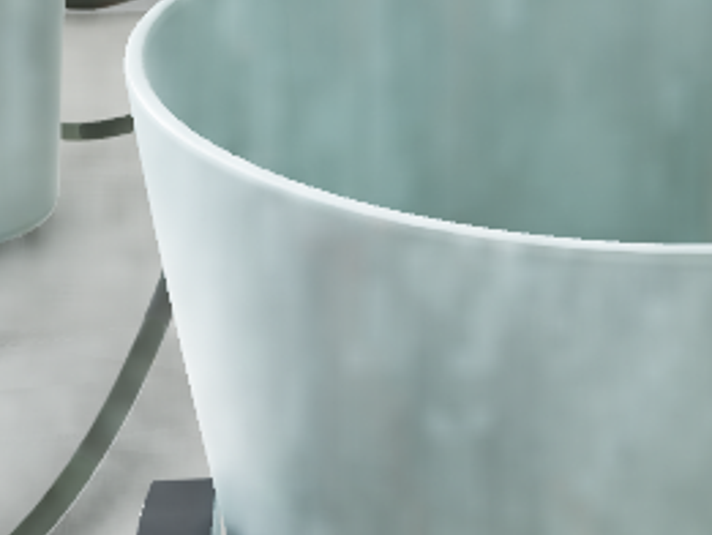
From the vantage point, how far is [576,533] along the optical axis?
0.377 ft

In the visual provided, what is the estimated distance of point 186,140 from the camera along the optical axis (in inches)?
4.65

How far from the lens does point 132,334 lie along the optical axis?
1.150 feet

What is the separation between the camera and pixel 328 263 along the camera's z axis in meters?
0.110

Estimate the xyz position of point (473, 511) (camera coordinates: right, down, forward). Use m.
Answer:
(0.009, 0.019, 0.116)

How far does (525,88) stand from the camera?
18.5cm

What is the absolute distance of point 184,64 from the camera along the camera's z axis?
0.500 ft

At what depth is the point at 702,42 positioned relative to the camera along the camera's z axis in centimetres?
17.9

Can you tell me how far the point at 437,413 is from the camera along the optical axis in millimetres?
112

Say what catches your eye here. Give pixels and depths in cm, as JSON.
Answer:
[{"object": "cup", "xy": [541, 320], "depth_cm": 10.5}]

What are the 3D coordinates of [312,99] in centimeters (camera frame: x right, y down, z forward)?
(-0.5, -1.9, 17.4)
